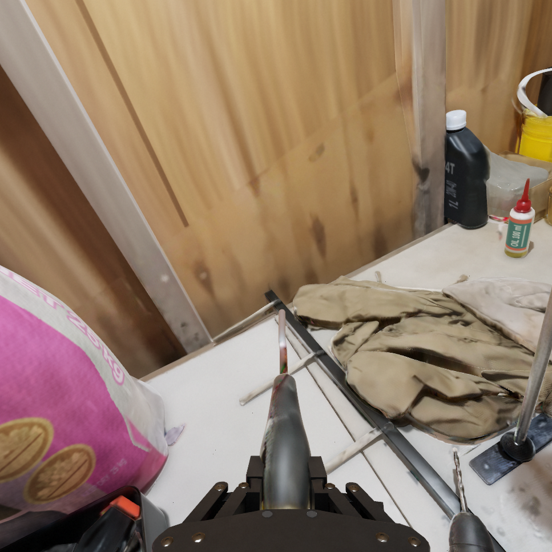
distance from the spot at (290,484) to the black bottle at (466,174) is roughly 74.6 cm
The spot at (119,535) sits 42.1 cm from the camera.
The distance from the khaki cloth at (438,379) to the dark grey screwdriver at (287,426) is 36.4 cm.
